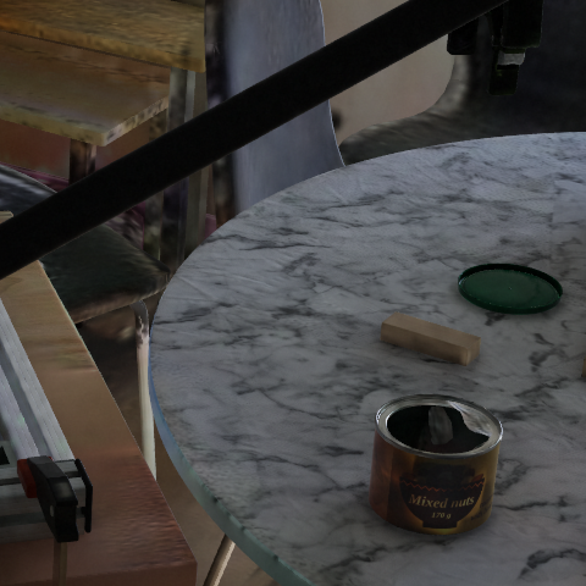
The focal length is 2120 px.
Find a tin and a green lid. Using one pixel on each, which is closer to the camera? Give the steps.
Tin: at (416, 487), depth ≈ 139.3 cm
Green lid: at (499, 292), depth ≈ 174.8 cm
Depths: 139.3 < 174.8
Closer to the camera: tin
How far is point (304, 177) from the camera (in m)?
2.51
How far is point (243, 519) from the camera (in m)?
1.41
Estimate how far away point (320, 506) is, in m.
1.43
